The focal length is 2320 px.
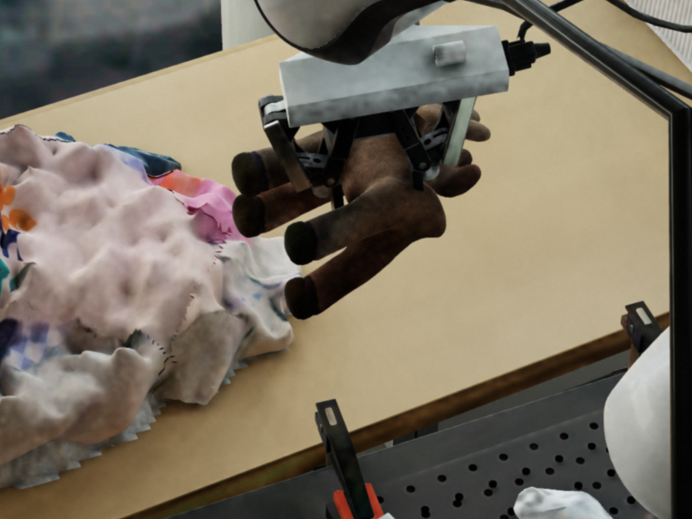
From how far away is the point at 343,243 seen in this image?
1496mm

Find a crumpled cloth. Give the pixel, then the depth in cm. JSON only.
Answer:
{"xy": [46, 420], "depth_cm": 168.5}

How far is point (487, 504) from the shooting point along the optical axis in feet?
5.523

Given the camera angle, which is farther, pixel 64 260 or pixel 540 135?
pixel 540 135

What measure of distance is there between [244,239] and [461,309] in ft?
0.601

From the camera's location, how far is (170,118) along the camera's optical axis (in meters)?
2.018

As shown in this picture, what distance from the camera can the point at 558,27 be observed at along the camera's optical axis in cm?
95.4

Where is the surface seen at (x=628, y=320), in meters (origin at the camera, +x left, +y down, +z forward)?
(-0.217, 0.047, 1.783)

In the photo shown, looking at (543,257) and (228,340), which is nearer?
(228,340)

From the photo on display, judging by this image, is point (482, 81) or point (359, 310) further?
point (359, 310)

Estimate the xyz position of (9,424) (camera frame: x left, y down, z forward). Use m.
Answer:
(0.243, 0.119, 1.671)

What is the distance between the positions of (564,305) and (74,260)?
15.55 inches

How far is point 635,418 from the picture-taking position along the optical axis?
118.9cm

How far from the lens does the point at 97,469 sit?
1736 mm

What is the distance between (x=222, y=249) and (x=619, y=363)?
1.092m

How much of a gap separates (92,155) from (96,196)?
0.158ft

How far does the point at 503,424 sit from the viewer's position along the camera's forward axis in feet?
5.752

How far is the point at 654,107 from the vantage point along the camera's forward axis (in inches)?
34.75
